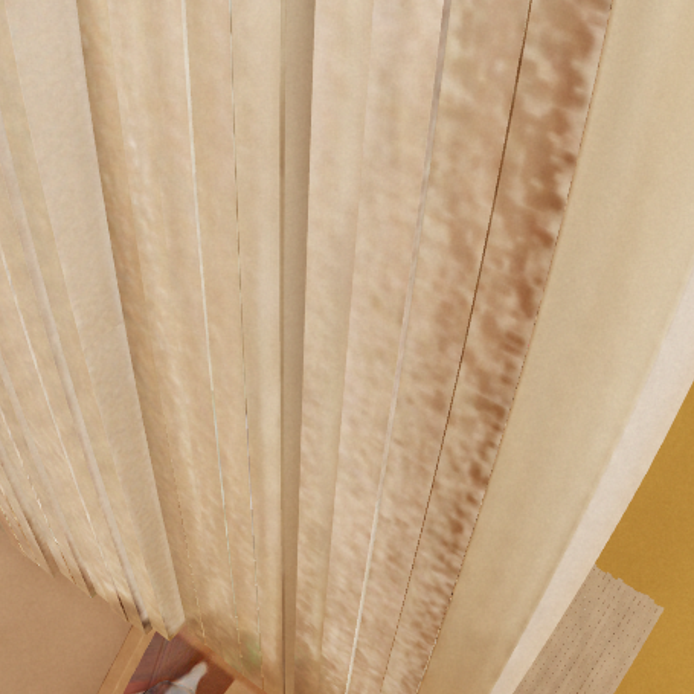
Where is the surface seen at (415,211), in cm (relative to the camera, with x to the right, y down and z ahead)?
(1.0, -2.0, 11.0)

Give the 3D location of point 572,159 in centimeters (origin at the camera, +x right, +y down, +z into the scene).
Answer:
(2.8, -2.4, 9.2)

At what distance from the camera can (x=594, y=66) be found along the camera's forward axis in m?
0.084

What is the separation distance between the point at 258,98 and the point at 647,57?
0.091 meters

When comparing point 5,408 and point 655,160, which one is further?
point 5,408

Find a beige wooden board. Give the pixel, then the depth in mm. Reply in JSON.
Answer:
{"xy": [594, 377], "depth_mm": 59}

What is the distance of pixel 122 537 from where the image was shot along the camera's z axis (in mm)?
246

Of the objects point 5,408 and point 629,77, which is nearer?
point 629,77

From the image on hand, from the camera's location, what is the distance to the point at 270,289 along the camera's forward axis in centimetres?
14.9

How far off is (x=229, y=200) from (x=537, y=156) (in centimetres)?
6.6

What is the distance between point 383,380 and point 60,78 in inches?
3.51

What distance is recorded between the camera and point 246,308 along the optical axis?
15.7 cm

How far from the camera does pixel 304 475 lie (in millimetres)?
166

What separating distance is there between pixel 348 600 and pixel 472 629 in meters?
0.098

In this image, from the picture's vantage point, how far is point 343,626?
0.623 ft

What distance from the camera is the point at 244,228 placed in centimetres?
14.4

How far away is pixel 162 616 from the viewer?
0.273m
